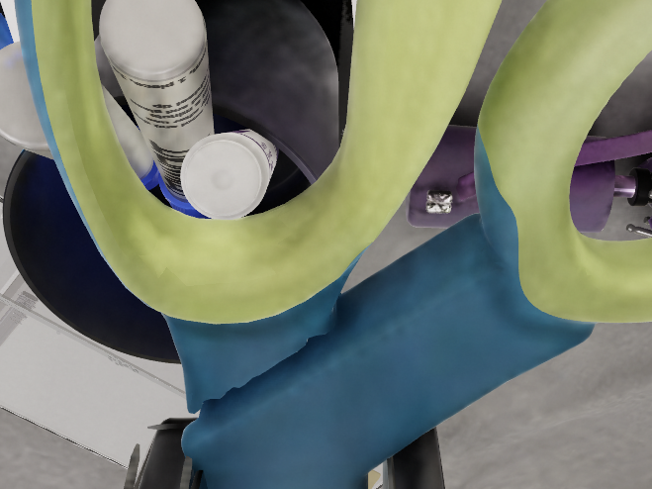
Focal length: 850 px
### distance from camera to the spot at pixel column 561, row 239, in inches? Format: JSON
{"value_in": 3.0}

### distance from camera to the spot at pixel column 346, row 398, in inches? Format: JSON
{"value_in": 3.7}

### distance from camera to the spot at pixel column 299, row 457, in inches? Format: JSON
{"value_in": 4.0}

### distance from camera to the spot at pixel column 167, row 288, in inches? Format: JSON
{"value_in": 3.2}

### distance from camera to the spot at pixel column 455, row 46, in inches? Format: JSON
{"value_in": 2.6}

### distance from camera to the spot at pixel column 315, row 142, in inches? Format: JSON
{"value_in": 8.3}

